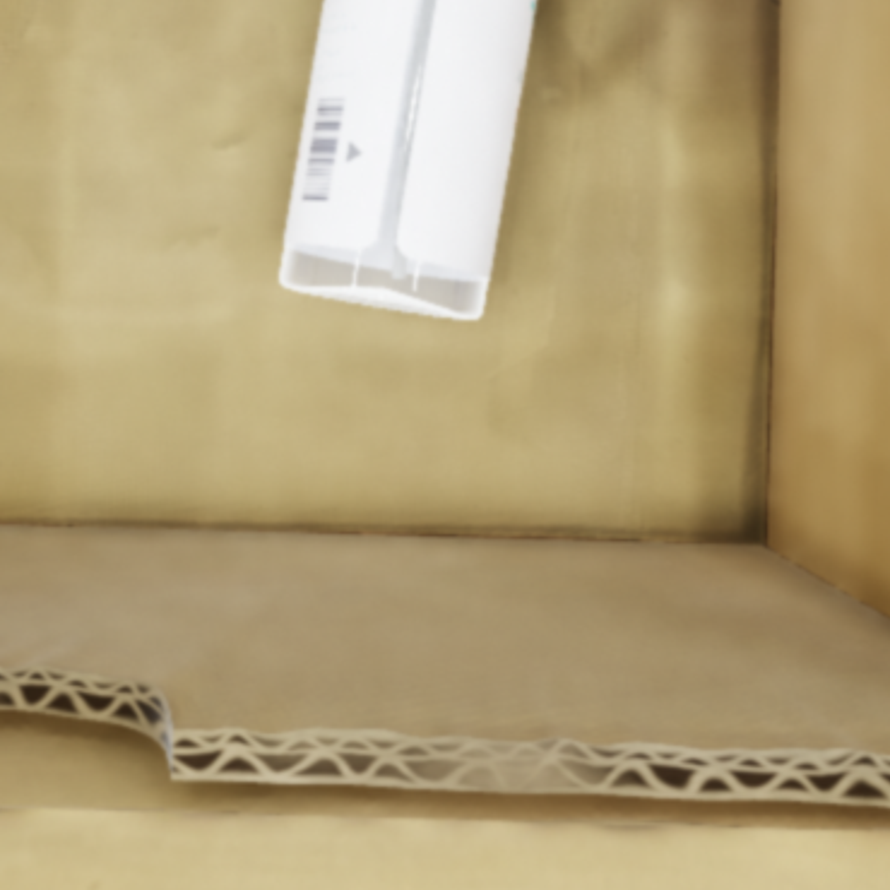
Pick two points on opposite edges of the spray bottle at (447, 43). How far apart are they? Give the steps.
Real span ≈ 3.8 cm
Opposite edges: (320, 22), (526, 56)
Apparent span = √((526 − 320)² + (56 − 22)²) = 209 px
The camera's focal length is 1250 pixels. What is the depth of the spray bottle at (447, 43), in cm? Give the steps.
Distance = focal length × real span ÷ apparent span = 1250 × 3.8 ÷ 209 = 22.7 cm
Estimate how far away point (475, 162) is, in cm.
22.3
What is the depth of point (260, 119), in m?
0.26
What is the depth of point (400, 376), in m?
0.26
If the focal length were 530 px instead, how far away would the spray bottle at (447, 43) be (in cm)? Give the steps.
Distance = focal length × real span ÷ apparent span = 530 × 3.8 ÷ 209 = 9.6 cm
